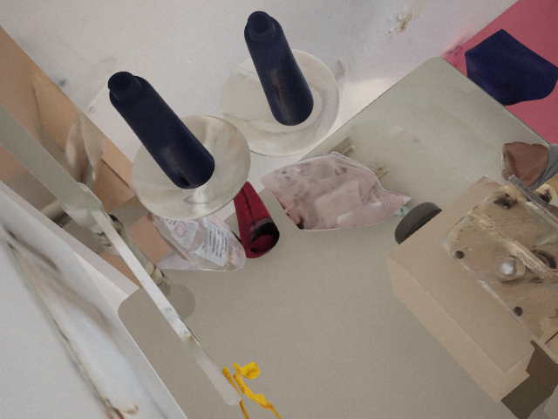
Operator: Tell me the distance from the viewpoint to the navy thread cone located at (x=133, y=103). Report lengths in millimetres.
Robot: 619 mm
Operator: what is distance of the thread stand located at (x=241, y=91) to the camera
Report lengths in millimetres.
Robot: 768 mm
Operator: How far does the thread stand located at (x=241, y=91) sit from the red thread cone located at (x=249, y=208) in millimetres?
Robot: 198 mm
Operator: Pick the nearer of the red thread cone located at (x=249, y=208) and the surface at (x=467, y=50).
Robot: the red thread cone located at (x=249, y=208)
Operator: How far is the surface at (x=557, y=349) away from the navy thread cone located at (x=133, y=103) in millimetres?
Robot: 410 mm
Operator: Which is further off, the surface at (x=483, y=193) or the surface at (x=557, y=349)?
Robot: the surface at (x=483, y=193)
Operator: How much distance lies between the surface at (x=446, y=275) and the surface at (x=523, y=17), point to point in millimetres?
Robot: 948 mm
